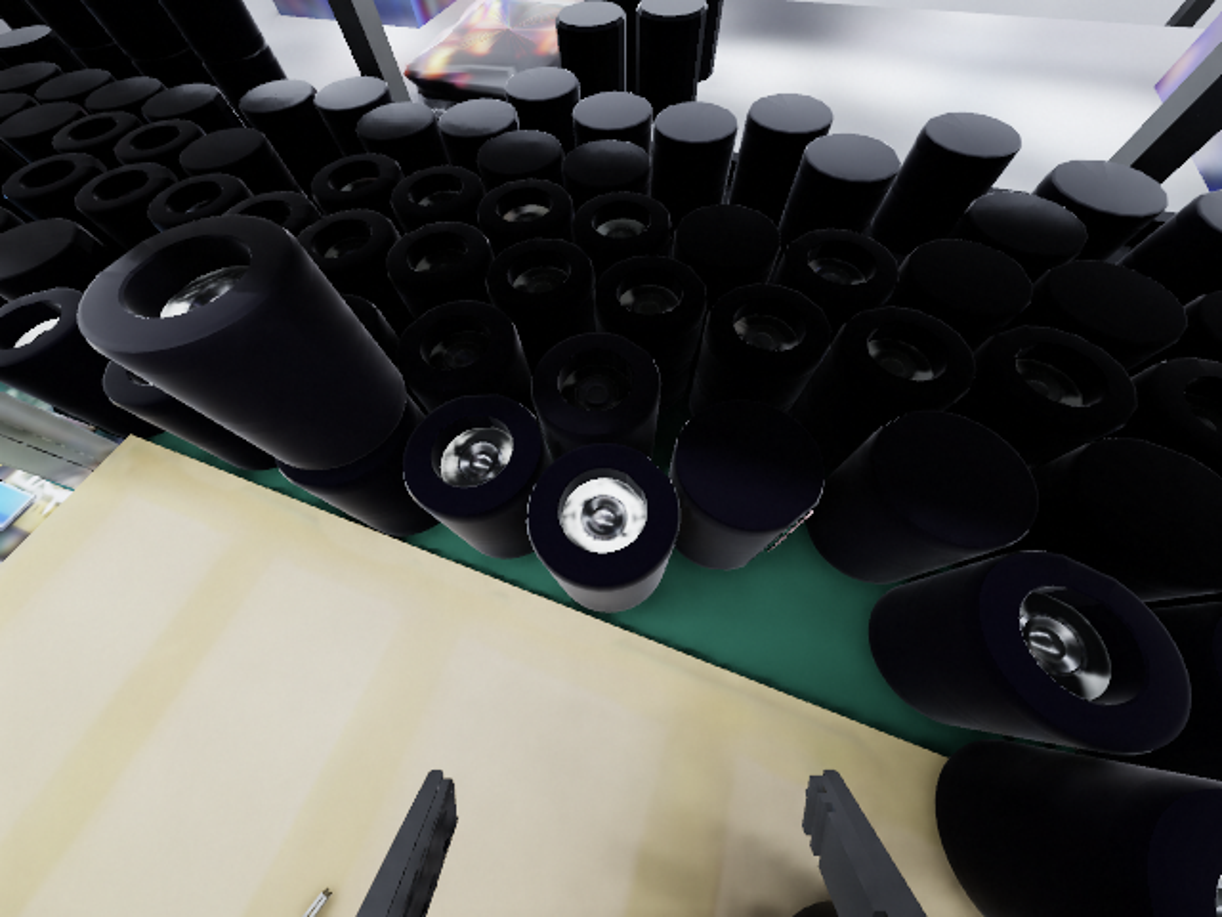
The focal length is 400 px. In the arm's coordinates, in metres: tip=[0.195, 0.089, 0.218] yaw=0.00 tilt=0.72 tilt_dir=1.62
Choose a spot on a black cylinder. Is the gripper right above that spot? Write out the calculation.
Black cylinder: at (734, 449)
Where the gripper would land: (629, 719)
Error right in the picture ≈ 0.064 m
Error up in the picture ≈ 0.144 m
Picture right, in the arm's axes = (cos(yaw), sin(yaw)) = (cos(0.00), sin(0.00)) = (1.000, 0.000)
Picture up, in the arm's axes = (-sin(yaw), cos(yaw)) = (0.000, 1.000)
Move = error right × picture right + error up × picture up = 0.064 × (1.000, 0.000) + 0.144 × (0.000, 1.000) = (0.064, 0.144) m
New position = tip + move = (0.195, 0.089) + (0.064, 0.144) = (0.259, 0.233) m
Distance to move = √(0.064² + 0.144²) = 0.158 m
Lined up (within 0.02 m)? 0.158 ≥ 0.02, so no
